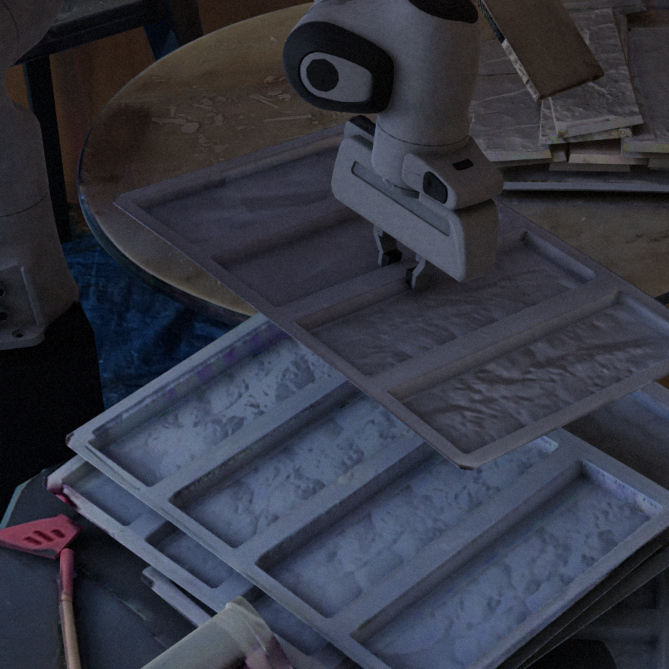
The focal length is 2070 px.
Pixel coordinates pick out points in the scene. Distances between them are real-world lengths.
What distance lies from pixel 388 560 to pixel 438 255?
290 mm

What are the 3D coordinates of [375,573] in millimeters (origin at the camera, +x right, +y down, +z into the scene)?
(38, 222, 1921)

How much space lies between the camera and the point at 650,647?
1907 mm

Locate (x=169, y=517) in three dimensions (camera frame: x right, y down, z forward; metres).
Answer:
(-0.159, 0.176, 1.990)

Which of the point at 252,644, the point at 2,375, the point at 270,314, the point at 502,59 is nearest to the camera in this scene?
the point at 252,644

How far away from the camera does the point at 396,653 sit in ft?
6.046

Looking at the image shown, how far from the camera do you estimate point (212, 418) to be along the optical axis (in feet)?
6.989

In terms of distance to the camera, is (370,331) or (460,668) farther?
(370,331)

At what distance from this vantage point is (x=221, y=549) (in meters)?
1.946

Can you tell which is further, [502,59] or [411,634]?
[502,59]

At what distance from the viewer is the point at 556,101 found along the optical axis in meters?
2.483

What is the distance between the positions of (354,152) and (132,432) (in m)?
0.379

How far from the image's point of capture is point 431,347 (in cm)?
193.3

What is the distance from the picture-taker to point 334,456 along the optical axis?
2057 mm

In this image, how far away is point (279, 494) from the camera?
202.2 cm

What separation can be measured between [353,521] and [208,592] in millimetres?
156

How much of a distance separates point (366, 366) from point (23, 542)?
0.416 metres

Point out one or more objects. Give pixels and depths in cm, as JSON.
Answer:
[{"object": "long rectangular slab", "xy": [526, 29], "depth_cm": 244.7}, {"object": "pink spatula", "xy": [55, 528], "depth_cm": 206.3}]
